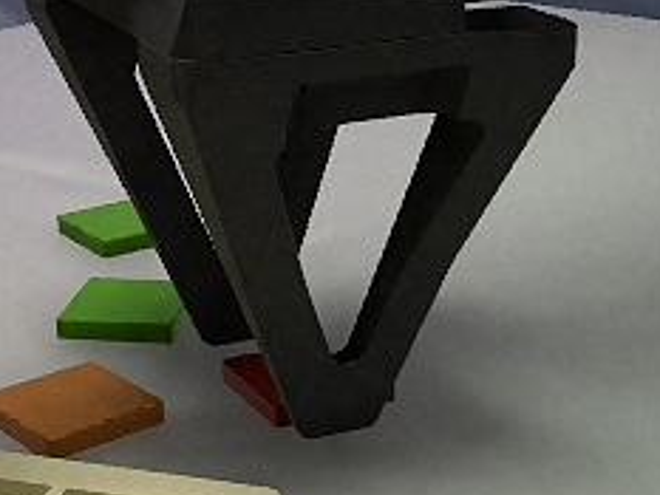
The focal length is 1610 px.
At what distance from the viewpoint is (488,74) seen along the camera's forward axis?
249mm

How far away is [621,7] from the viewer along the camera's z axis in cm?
72.4

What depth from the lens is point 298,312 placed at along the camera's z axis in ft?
0.869

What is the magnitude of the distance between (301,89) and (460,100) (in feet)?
0.083

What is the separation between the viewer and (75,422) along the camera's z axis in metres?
0.286

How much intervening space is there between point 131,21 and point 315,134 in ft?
0.252

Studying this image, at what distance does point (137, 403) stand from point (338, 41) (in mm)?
90

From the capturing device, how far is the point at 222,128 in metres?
0.234

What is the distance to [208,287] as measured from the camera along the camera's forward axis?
315 mm

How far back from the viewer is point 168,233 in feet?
1.012

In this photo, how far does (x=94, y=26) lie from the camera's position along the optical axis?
29.2 centimetres

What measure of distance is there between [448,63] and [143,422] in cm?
9.3

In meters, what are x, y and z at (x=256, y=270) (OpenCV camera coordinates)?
(-0.012, 0.004, 0.255)

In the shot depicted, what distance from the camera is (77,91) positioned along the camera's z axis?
0.301 meters

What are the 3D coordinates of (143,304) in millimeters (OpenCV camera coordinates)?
(-40, 12, 340)

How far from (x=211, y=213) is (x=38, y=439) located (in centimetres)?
6.0

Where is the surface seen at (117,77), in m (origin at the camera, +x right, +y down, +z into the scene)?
(-0.039, -0.031, 0.297)
